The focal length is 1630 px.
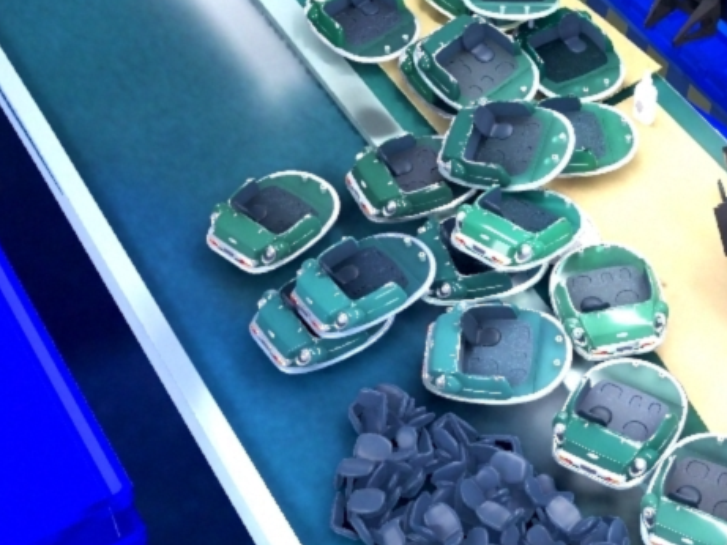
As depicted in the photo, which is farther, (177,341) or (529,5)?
(529,5)

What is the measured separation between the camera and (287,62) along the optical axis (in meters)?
2.582

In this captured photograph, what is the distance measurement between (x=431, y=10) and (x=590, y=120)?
0.382 m

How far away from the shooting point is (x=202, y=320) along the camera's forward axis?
2.248m

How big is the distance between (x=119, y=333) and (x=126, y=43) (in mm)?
714

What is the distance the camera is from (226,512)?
2.869 meters

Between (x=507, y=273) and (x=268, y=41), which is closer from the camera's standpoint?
(x=507, y=273)

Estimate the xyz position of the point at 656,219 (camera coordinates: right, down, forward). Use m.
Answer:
(0.414, -0.075, 2.285)

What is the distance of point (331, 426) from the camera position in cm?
211.7

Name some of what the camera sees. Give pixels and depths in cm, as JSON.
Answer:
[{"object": "blue seat", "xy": [358, 503], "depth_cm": 198.1}, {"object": "green shell", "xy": [532, 347], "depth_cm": 211.2}]

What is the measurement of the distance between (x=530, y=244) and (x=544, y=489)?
32.0 centimetres

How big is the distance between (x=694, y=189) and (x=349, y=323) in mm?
568

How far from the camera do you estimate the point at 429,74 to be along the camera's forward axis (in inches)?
94.22

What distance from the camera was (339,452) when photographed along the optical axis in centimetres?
208.9

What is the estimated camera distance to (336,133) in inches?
97.25

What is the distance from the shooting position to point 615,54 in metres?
2.462

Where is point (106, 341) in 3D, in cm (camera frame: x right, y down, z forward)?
(-49.3, 13.1, 314.1)
